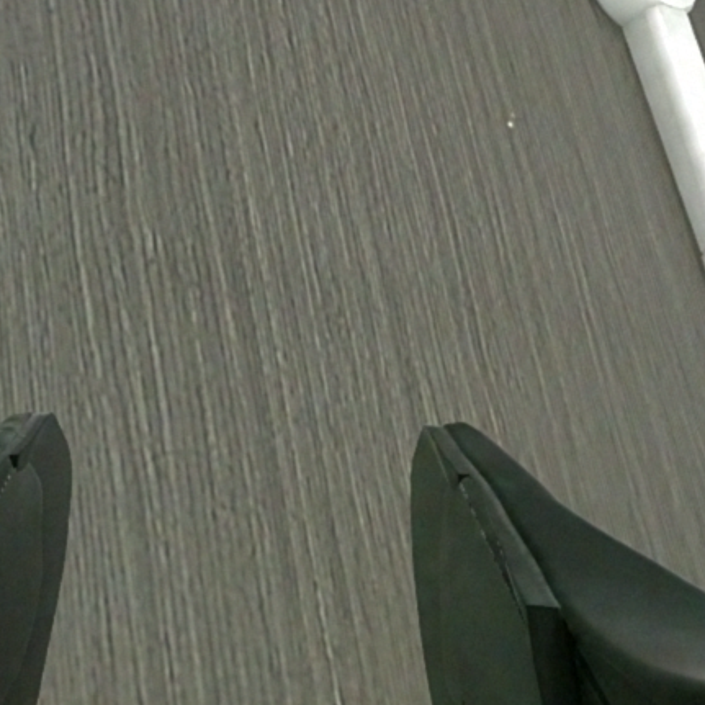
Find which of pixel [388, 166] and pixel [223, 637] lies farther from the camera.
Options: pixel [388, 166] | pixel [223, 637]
pixel [388, 166]
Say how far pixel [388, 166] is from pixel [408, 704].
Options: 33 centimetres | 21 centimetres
21 centimetres
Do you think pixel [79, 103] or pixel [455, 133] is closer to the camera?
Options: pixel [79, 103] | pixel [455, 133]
pixel [79, 103]
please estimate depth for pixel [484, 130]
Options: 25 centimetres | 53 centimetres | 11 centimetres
53 centimetres
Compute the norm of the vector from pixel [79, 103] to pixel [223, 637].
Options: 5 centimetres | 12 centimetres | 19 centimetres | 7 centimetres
19 centimetres
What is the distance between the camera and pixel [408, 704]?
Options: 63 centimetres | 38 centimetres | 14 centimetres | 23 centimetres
38 centimetres
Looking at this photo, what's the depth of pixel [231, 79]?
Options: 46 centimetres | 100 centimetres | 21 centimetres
46 centimetres
